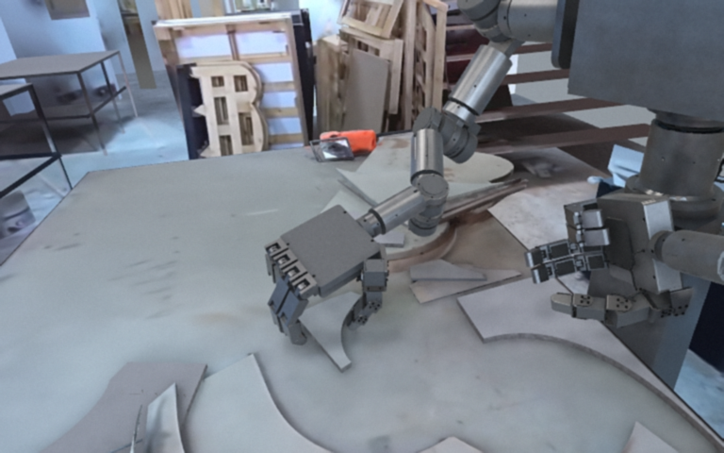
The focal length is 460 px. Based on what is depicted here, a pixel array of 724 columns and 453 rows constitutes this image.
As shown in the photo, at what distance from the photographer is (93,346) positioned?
821 millimetres

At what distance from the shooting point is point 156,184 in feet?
4.98

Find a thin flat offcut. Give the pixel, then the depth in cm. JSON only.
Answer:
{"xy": [445, 288], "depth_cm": 90.1}

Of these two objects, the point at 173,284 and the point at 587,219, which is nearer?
the point at 587,219

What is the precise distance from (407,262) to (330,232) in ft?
0.86

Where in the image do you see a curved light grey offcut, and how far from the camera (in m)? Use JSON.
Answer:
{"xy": [489, 307], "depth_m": 0.827}

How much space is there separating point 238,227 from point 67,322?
43.6 cm

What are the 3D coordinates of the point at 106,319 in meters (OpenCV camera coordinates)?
(-0.491, 0.179, 0.889)

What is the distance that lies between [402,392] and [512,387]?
0.533 feet

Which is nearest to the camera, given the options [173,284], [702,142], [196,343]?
[702,142]

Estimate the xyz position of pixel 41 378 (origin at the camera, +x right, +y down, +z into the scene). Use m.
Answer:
(-0.527, 0.250, 0.758)

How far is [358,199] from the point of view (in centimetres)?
119.7

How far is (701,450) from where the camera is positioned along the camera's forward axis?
574 millimetres

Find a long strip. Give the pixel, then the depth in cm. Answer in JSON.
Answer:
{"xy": [450, 215], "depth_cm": 105.9}

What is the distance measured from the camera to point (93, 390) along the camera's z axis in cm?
72.9

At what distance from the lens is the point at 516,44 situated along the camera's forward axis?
0.97 meters

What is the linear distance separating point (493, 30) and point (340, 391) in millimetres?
750

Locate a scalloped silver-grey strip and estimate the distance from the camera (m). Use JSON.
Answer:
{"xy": [161, 432], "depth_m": 0.614}

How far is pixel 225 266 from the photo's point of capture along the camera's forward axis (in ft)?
3.39

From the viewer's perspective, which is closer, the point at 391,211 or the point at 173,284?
the point at 391,211

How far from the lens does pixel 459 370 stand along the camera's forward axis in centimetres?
71.6
